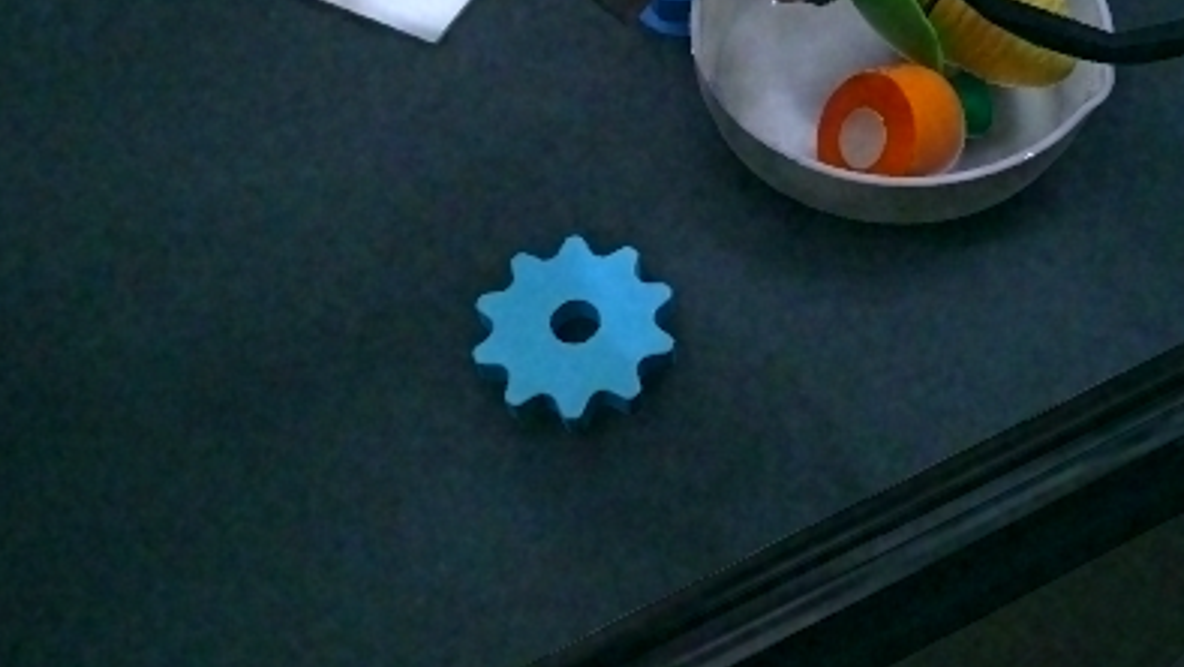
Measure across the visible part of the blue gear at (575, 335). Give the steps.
Physical size ≈ 4.7 cm
Opposite edges: (490, 335), (670, 335)
Size in the image = 670 − 490 = 180 px
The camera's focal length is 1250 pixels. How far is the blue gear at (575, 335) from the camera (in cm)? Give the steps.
Distance = focal length × physical size ÷ size in the image = 1250 × 4.7 ÷ 180 = 32.6 cm
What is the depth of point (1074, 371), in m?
0.319
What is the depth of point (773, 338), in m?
0.331
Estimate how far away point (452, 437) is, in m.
0.320
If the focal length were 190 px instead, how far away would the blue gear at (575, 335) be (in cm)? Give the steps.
Distance = focal length × physical size ÷ size in the image = 190 × 4.7 ÷ 180 = 5.0 cm
